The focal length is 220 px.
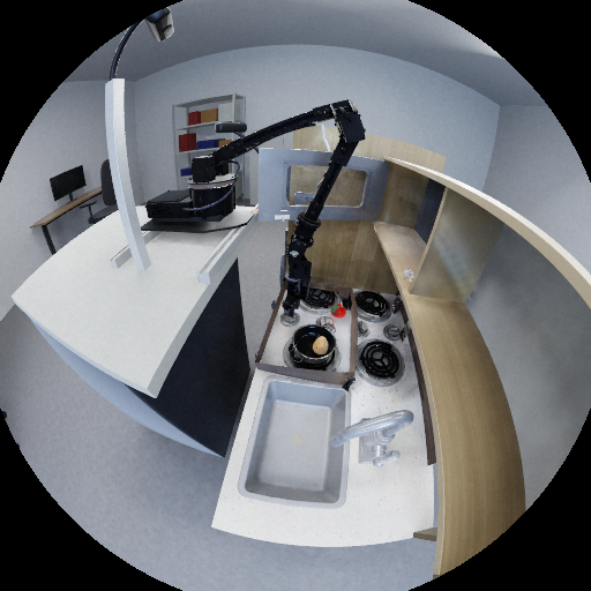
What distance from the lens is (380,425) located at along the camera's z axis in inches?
8.21

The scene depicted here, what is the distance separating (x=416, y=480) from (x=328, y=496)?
6.70 inches

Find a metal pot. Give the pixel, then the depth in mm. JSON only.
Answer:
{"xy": [305, 339], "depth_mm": 501}

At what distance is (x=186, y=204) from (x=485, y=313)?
1.792ft

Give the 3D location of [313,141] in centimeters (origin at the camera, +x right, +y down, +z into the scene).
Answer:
(4.3, -37.1, 43.2)

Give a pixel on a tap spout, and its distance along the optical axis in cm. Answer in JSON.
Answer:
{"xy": [396, 420], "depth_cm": 20.7}

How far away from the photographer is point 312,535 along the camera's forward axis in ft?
0.646

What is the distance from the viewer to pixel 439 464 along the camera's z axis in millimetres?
127

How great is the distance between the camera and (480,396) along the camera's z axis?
6.73 inches

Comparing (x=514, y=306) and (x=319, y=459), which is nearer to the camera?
(x=514, y=306)

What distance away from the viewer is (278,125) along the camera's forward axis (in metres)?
0.276

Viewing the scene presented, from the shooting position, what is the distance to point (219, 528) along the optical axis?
19.2cm

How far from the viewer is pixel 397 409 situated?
0.386m

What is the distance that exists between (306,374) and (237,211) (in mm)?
375

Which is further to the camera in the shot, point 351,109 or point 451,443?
point 351,109

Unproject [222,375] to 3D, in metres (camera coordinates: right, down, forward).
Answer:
(-0.239, 0.262, 0.650)

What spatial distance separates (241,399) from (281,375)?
65.7cm

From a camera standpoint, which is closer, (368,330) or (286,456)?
(286,456)

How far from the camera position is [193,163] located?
0.296 meters
